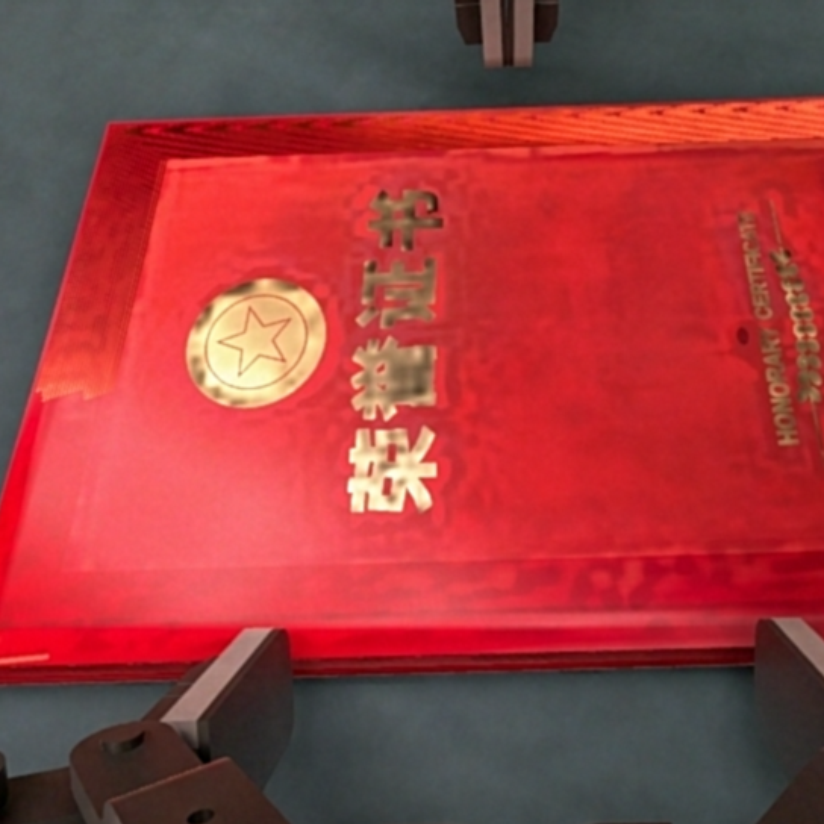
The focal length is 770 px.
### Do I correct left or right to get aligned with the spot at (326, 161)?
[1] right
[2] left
[2]

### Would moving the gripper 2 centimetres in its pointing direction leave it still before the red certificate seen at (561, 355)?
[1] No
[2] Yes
[2]

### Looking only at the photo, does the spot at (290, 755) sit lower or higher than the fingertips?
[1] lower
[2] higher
[1]

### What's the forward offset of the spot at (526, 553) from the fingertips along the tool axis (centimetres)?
1.8 centimetres.

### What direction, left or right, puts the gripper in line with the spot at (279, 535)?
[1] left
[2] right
[1]

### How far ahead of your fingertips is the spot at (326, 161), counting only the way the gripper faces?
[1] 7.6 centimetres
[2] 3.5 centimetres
[1]

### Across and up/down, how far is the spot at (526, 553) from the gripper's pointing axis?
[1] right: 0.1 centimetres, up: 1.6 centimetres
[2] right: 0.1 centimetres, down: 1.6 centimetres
[1]

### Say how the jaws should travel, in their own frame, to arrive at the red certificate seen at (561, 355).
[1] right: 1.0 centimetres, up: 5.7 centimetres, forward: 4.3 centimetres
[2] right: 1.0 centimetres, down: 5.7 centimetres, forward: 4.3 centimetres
[1]

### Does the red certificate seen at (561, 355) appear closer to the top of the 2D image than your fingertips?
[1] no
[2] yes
[2]

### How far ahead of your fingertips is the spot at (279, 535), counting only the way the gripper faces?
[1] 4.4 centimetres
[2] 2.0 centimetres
[2]

